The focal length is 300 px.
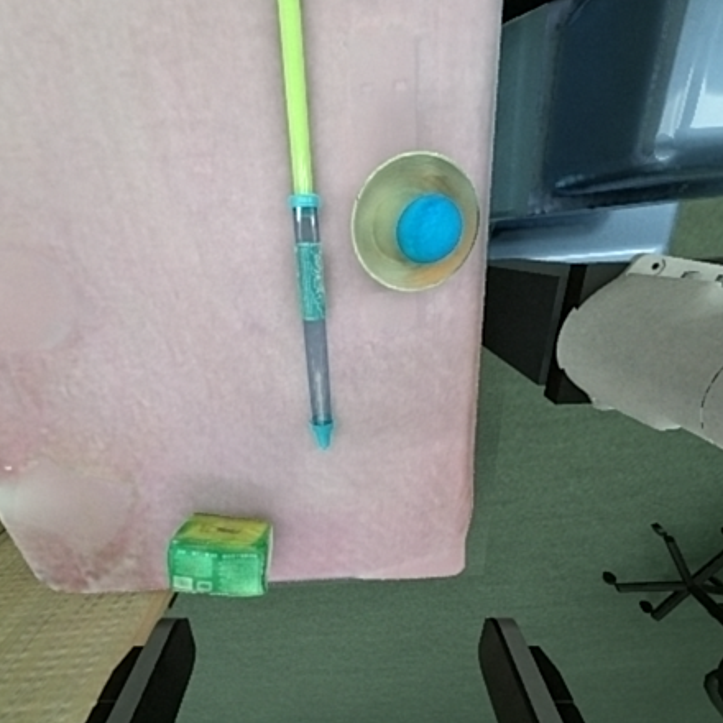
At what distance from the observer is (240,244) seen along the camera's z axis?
0.320 m

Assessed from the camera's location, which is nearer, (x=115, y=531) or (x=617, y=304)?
(x=617, y=304)

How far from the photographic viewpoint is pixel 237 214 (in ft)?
1.016

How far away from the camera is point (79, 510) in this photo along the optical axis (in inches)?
17.08

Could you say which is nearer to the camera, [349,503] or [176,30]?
[176,30]

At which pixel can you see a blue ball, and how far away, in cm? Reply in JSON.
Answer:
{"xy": [436, 214], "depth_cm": 26.9}

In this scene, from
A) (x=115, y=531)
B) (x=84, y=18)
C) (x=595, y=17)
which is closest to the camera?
(x=84, y=18)

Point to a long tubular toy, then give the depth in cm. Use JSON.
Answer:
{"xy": [317, 324], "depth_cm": 33.0}

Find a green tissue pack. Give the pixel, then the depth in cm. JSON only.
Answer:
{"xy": [242, 561], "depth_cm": 41.3}

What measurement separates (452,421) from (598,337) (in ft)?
0.613

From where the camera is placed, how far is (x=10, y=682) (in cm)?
41.7

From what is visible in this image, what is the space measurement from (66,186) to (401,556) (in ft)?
2.160

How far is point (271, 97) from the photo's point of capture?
277 mm

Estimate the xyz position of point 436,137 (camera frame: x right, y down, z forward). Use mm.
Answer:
(69, -223, 302)

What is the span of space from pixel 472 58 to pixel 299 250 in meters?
0.235

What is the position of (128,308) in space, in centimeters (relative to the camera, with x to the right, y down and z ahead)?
(-27.6, -6.3, 33.4)

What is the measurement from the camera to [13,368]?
0.348m

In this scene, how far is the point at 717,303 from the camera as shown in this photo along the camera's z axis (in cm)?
27.2

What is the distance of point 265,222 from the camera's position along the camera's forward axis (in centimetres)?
31.5

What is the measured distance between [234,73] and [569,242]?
0.717 m
